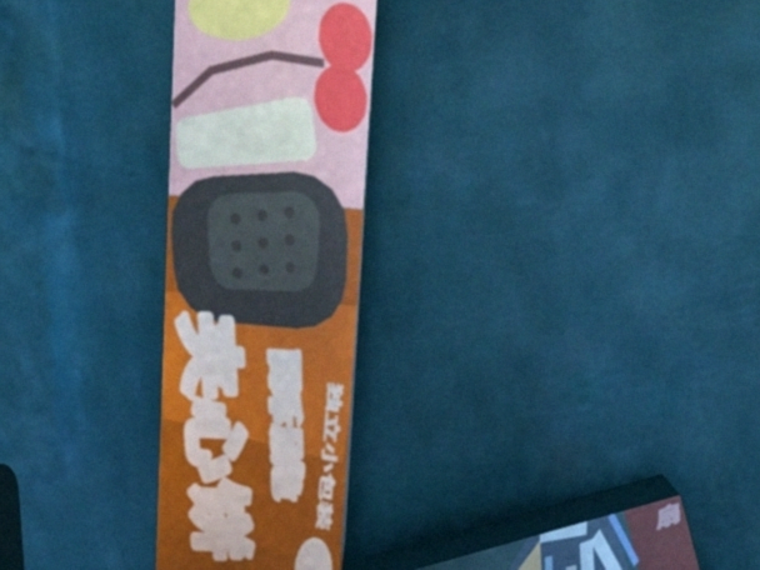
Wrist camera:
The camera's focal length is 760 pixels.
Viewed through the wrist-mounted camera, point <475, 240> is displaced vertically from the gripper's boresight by 2 cm up.
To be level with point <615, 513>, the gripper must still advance 14 cm.
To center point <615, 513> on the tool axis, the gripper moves 7 cm right and 7 cm down.
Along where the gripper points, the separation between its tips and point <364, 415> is 16 cm.
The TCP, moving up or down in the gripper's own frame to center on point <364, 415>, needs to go 4 cm down.
